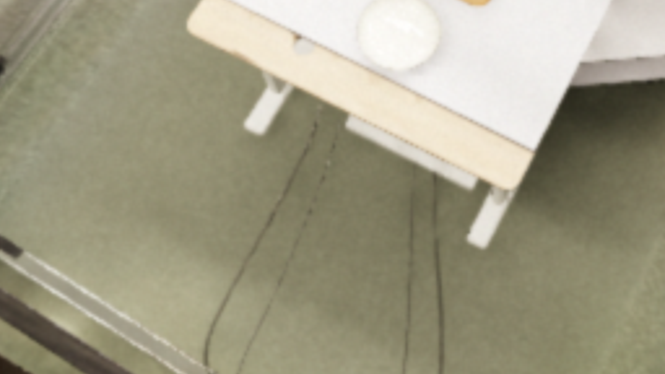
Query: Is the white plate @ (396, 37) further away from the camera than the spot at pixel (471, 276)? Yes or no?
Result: no
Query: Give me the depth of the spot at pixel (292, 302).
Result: 2.62 m
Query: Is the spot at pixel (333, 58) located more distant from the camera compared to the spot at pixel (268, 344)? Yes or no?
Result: no
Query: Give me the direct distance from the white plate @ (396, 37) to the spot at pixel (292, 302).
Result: 0.86 m
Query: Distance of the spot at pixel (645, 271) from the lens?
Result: 2.54 m
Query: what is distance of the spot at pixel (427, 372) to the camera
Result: 2.53 m
